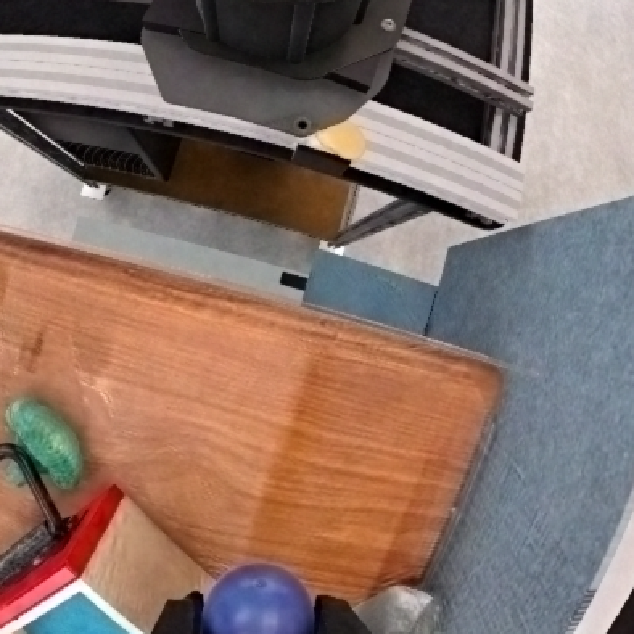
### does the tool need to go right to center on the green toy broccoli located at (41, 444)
No

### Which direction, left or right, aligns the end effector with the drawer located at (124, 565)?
left

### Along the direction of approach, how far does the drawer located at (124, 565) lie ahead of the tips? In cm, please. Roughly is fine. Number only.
5

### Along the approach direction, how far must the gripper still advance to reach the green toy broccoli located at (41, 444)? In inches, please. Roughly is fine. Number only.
3

